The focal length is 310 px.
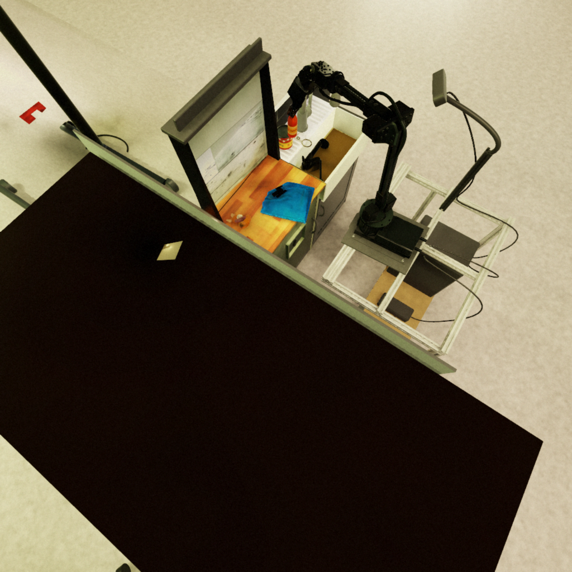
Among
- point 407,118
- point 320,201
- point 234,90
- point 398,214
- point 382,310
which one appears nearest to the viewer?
point 407,118

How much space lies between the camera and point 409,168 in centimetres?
109.3

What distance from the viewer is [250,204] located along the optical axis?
106.3cm

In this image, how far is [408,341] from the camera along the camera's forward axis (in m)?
0.729

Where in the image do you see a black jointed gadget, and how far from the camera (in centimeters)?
[308, 166], 117.9 centimeters

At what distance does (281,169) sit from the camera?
3.643 ft

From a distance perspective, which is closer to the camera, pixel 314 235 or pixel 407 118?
pixel 407 118

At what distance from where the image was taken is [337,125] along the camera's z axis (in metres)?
1.278

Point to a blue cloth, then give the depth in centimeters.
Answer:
(296, 206), 104.5 centimeters

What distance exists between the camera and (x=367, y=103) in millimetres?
685

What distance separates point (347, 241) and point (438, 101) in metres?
0.429

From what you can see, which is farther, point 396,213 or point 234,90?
point 396,213

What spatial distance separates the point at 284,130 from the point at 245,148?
0.199 meters

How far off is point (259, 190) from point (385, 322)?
0.736 meters

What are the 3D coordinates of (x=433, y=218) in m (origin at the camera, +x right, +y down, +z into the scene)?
(0.493, -0.225, 1.025)

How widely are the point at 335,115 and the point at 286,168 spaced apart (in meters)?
0.358

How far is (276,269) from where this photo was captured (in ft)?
2.860

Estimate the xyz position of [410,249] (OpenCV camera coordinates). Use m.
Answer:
(0.371, -0.108, 0.914)

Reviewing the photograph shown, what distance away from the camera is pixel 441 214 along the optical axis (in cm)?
103.1
